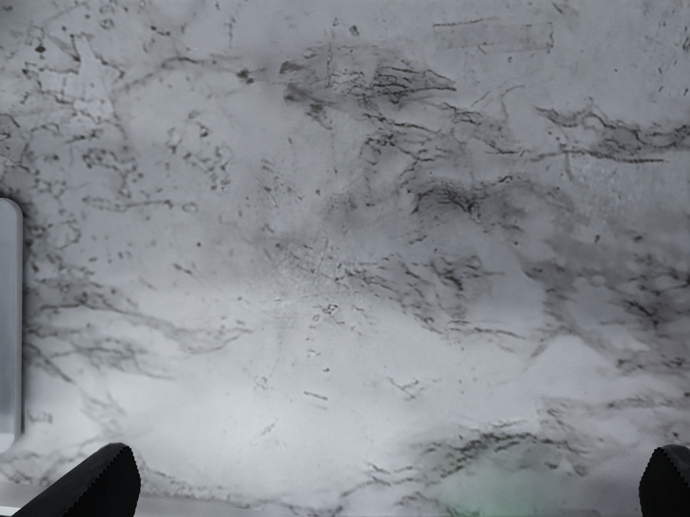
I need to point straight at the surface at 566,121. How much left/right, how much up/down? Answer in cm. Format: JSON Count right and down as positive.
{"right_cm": 9.4, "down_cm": -2.2}
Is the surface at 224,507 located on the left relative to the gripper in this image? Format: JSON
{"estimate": true}
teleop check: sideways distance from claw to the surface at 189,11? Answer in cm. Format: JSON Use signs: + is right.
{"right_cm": -8.4}
